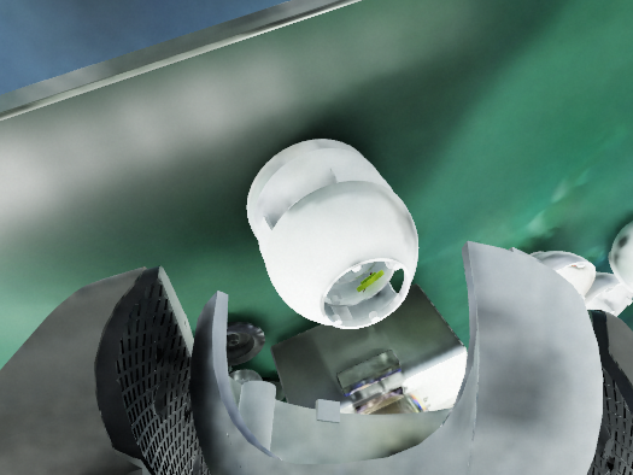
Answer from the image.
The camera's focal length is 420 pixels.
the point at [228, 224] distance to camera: 23.8 cm
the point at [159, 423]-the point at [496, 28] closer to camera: the point at [159, 423]
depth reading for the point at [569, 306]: 5.9 cm
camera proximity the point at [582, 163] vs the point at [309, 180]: the point at [309, 180]
